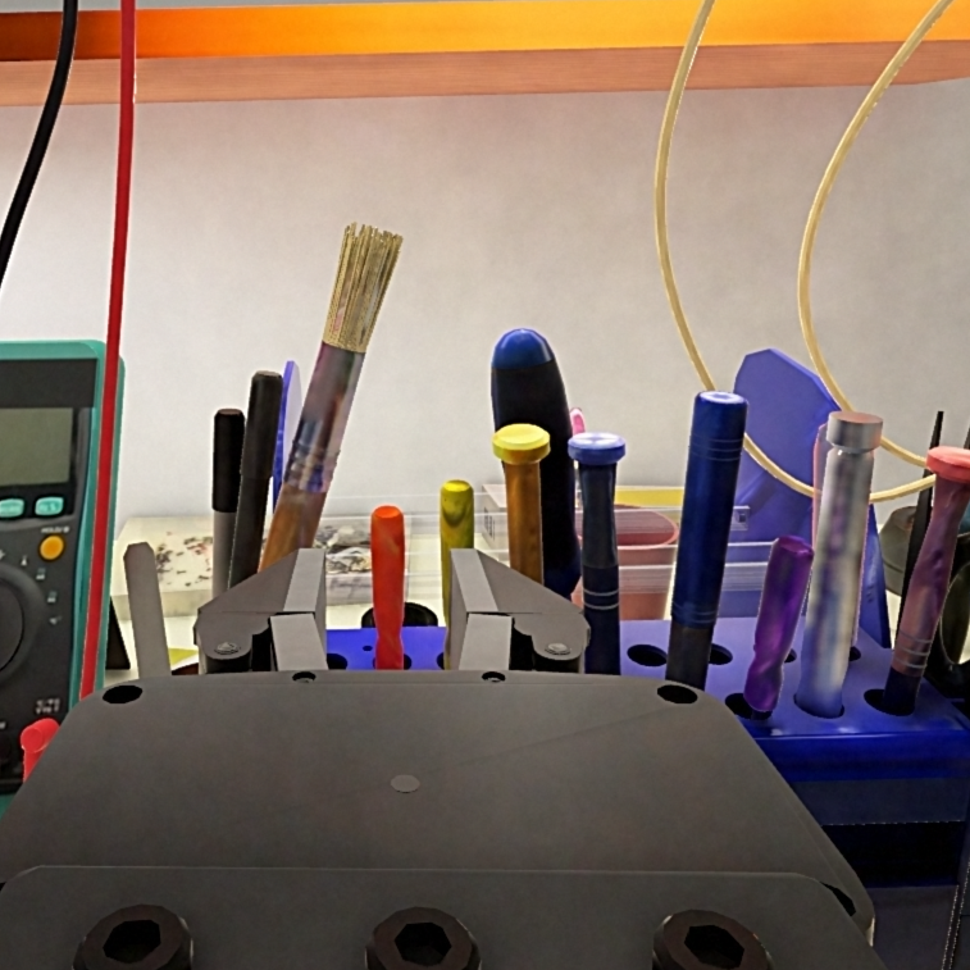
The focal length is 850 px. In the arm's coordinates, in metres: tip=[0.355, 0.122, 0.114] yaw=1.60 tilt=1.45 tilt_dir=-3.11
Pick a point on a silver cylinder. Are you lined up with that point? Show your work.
Silver cylinder: pixel (838, 511)
Where the gripper would land if lowered straight down: (392, 827)
Gap right in the image ≈ 0.123 m
Gap up in the image ≈ 0.034 m
Image right, in the arm's axes = (cos(yaw), sin(yaw)) = (cos(1.60), sin(1.60)) = (-0.029, 1.000)
Image up, in the arm's axes = (-sin(yaw), cos(yaw)) = (-1.000, -0.029)
Move = gap right × image right + gap up × image up = 0.123 × (-0.029, 1.000) + 0.034 × (-1.000, -0.029) = (-0.038, 0.122) m
New position = tip + move = (0.355, 0.122) + (-0.038, 0.122) = (0.317, 0.244) m
Length of the move = √((-0.038)² + 0.122²) = 0.128 m
Lined up (within 0.02 m)? 0.128 ≥ 0.02, so no
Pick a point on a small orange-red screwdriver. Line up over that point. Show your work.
Small orange-red screwdriver: pixel (383, 596)
Where the gripper would land if lowered straight down: (392, 827)
Gap right in the image ≈ 0.000 m
Gap up in the image ≈ 0.052 m
Image right, in the arm's axes = (cos(yaw), sin(yaw)) = (cos(1.60), sin(1.60)) = (-0.029, 1.000)
Image up, in the arm's axes = (-sin(yaw), cos(yaw)) = (-1.000, -0.029)
Move = gap right × image right + gap up × image up = 0.000 × (-0.029, 1.000) + 0.052 × (-1.000, -0.029) = (-0.052, -0.002) m
New position = tip + move = (0.355, 0.122) + (-0.052, -0.002) = (0.303, 0.120) m
Length of the move = √((-0.052)² + (-0.002)²) = 0.052 m
Lined up to begin with (within 0.02 m)? 0.052 ≥ 0.02, so no
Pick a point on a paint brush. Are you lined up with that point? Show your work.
Paint brush: pixel (365, 278)
Where the gripper would land if lowered straight down: (392, 827)
Gap right in the image ≈ -0.003 m
Gap up in the image ≈ 0.053 m
Image right, in the arm's axes = (cos(yaw), sin(yaw)) = (cos(1.60), sin(1.60)) = (-0.029, 1.000)
Image up, in the arm's axes = (-sin(yaw), cos(yaw)) = (-1.000, -0.029)
Move = gap right × image right + gap up × image up = -0.003 × (-0.029, 1.000) + 0.053 × (-1.000, -0.029) = (-0.053, -0.005) m
New position = tip + move = (0.355, 0.122) + (-0.053, -0.005) = (0.302, 0.117) m
Length of the move = √((-0.053)² + (-0.005)²) = 0.053 m
Lined up (within 0.02 m)? 0.053 ≥ 0.02, so no
